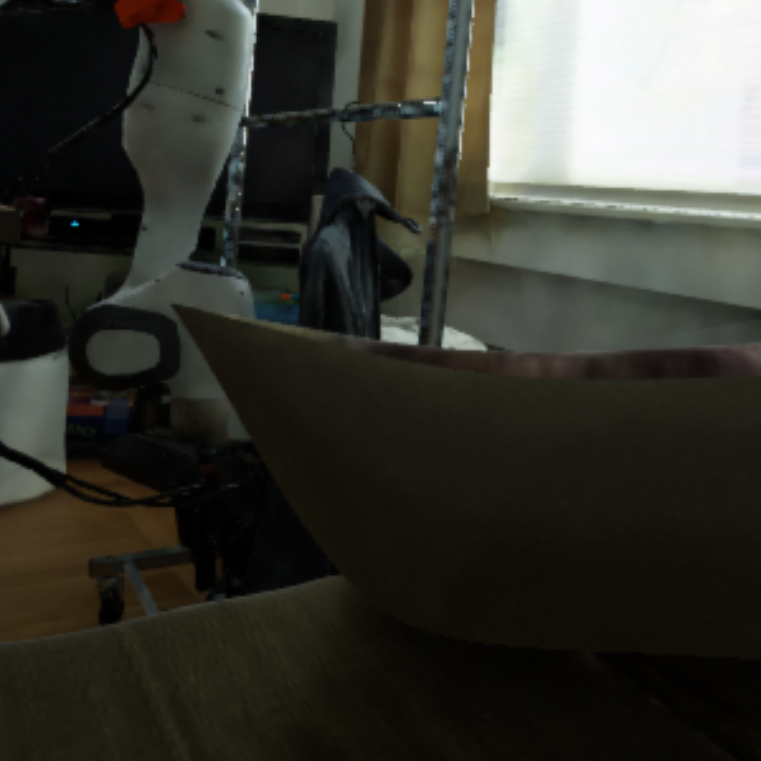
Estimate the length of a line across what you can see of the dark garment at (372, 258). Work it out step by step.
Physical span ≈ 14.7 cm
Endpoints: (304, 243), (410, 267)
Apparent span = √((410 − 304)² + (267 − 243)²) = 109 px
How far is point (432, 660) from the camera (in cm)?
50.9
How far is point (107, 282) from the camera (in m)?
2.46
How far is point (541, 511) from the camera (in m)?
0.34
